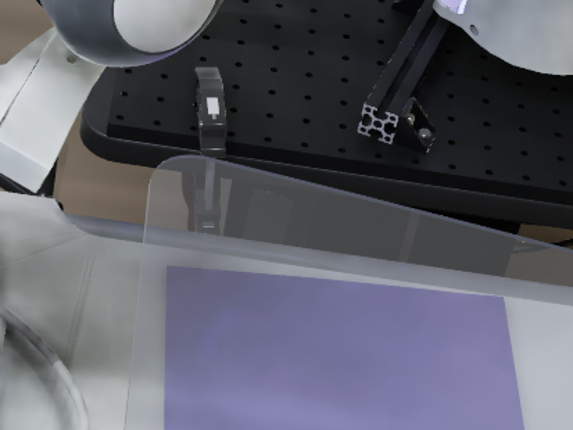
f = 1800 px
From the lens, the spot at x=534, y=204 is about 4.8 ft away.
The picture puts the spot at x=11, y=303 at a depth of 4.3 ft.
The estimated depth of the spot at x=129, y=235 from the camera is 4.6 ft.
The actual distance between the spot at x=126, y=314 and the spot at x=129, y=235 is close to 0.3 ft.
